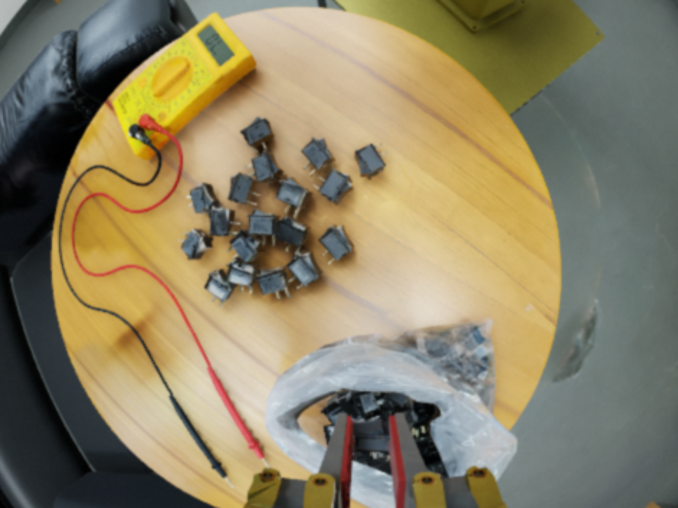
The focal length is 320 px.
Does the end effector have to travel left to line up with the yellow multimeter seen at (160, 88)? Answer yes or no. Yes
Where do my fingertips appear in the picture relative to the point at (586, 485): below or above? Above
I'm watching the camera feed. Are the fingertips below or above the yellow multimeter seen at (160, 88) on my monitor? Below
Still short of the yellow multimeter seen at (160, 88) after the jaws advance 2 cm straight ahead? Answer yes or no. Yes
